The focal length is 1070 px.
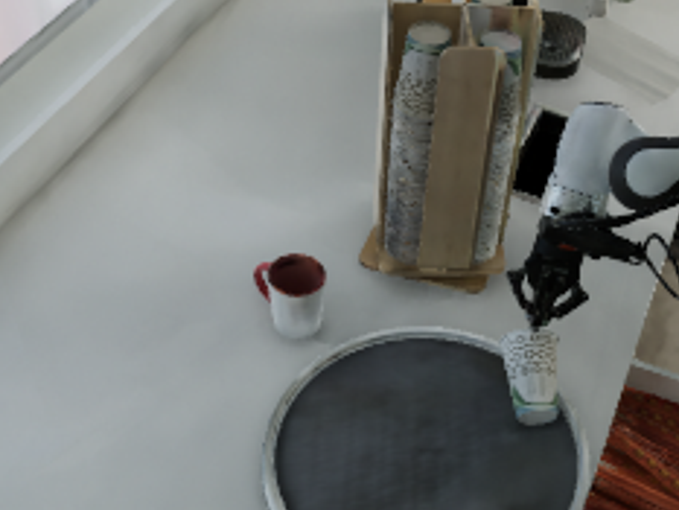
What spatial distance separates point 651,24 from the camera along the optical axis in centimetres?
233.8

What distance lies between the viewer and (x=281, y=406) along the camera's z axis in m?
1.550

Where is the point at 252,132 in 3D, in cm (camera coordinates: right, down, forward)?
(-15.5, -22.4, 203.4)

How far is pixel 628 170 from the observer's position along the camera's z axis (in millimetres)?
1376

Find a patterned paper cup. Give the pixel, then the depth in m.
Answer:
(523, 368), 1.522 m

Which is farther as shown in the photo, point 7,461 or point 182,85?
point 182,85

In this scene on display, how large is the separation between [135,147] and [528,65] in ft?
2.541

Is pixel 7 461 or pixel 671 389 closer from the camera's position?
pixel 7 461

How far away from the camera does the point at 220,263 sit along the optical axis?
179.7 cm

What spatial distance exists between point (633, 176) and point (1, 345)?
37.68 inches

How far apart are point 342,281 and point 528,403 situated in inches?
16.32

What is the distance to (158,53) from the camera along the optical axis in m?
2.145

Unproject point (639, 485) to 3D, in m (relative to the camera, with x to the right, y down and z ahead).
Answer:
(0.477, 0.367, 1.649)

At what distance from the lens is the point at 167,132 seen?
6.649ft

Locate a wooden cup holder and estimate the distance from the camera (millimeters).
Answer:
(473, 103), 1511 millimeters

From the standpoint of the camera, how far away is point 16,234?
6.019 feet

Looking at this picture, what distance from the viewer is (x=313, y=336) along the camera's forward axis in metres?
1.689

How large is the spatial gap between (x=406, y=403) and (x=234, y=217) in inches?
19.59
